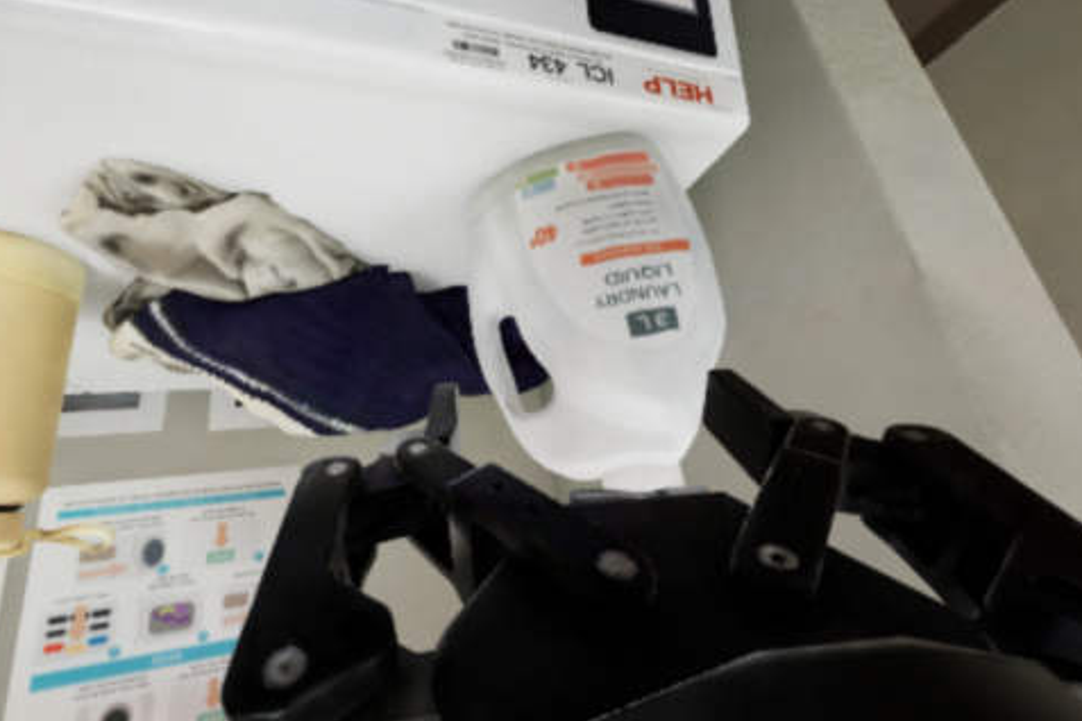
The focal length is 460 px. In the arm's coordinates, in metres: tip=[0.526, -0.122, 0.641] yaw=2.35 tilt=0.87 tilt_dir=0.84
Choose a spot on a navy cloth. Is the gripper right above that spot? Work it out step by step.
Navy cloth: at (345, 343)
Going straight down, the gripper lands: above the picture
Offset right in the picture ≈ -0.162 m
Offset up in the picture ≈ -0.246 m
Picture right, in the arm's axes = (cos(yaw), sin(yaw)) = (cos(2.35), sin(2.35)) = (-0.703, 0.711)
Picture up, in the arm's axes = (-sin(yaw), cos(yaw)) = (-0.711, -0.703)
Move = offset right × picture right + offset up × picture up = -0.162 × (-0.703, 0.711) + (-0.246) × (-0.711, -0.703) = (0.289, 0.058) m
Goal = tip + move = (0.526, -0.122) + (0.289, 0.058) = (0.815, -0.064) m
Distance to move = √(0.289² + 0.058²) = 0.295 m
Lined up (within 0.02 m)? 0.295 ≥ 0.02, so no
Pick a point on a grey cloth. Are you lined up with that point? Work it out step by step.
Grey cloth: at (196, 218)
Going straight down, the gripper lands: above the picture
Offset right in the picture ≈ -0.227 m
Offset up in the picture ≈ -0.116 m
Picture right, in the arm's axes = (cos(yaw), sin(yaw)) = (cos(2.35), sin(2.35)) = (-0.703, 0.711)
Picture up, in the arm's axes = (-sin(yaw), cos(yaw)) = (-0.711, -0.703)
Move = offset right × picture right + offset up × picture up = -0.227 × (-0.703, 0.711) + (-0.116) × (-0.711, -0.703) = (0.242, -0.080) m
Goal = tip + move = (0.526, -0.122) + (0.242, -0.080) = (0.768, -0.202) m
Distance to move = √(0.242² + (-0.080)²) = 0.255 m
Lined up (within 0.02 m)? 0.255 ≥ 0.02, so no
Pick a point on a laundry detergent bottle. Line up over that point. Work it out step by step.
Laundry detergent bottle: at (638, 239)
Going straight down, the gripper lands: above the picture
Offset right in the picture ≈ 0.082 m
Offset up in the picture ≈ -0.108 m
Picture right, in the arm's axes = (cos(yaw), sin(yaw)) = (cos(2.35), sin(2.35)) = (-0.703, 0.711)
Picture up, in the arm's axes = (-sin(yaw), cos(yaw)) = (-0.711, -0.703)
Move = offset right × picture right + offset up × picture up = 0.082 × (-0.703, 0.711) + (-0.108) × (-0.711, -0.703) = (0.019, 0.134) m
Goal = tip + move = (0.526, -0.122) + (0.019, 0.134) = (0.545, 0.012) m
Distance to move = √(0.019² + 0.134²) = 0.135 m
Already lined up (within 0.02 m)? 0.135 ≥ 0.02, so no
